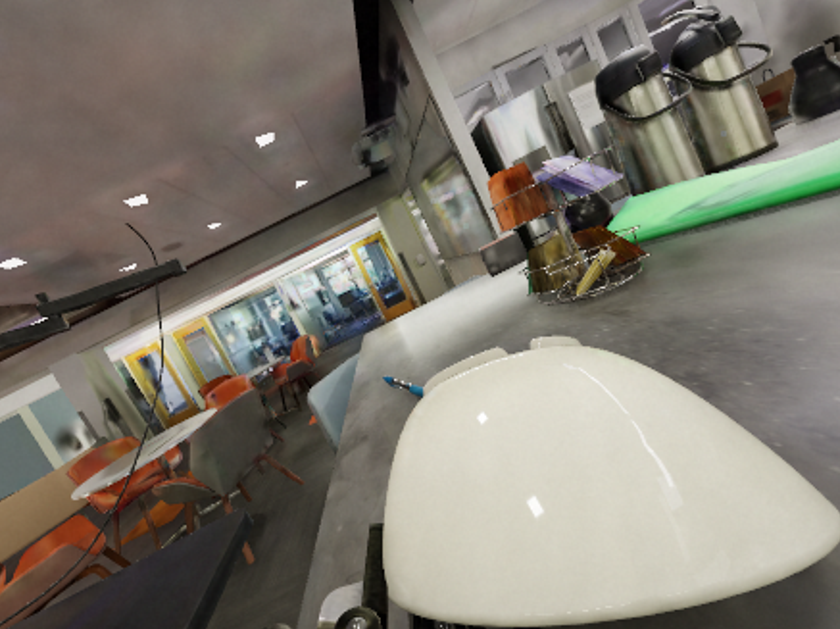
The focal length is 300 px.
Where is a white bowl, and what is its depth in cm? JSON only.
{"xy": [617, 520], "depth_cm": 6.0}
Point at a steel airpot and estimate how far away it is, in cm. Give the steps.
Position in the image: (717, 106)
Opposite edges: (702, 5), (752, 159)
Size in pixels = √((752 - 702)² + (159 - 5)²) = 162 px
True size ≈ 39.2 cm
Distance from the camera = focal length × true size / size in pixels = 300 × 39.2 / 162 = 72.6 cm
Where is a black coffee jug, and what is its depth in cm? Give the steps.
Position in the image: (827, 87)
Opposite edges: (805, 51), (831, 113)
Size in pixels = √((831 - 805)² + (113 - 51)²) = 67 px
True size ≈ 18.6 cm
Distance from the camera = focal length × true size / size in pixels = 300 × 18.6 / 67 = 83.3 cm
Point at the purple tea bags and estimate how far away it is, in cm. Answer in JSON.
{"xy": [581, 172], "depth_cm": 39.2}
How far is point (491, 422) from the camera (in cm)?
8.4
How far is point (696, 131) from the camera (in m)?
0.813
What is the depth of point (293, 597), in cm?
137.8
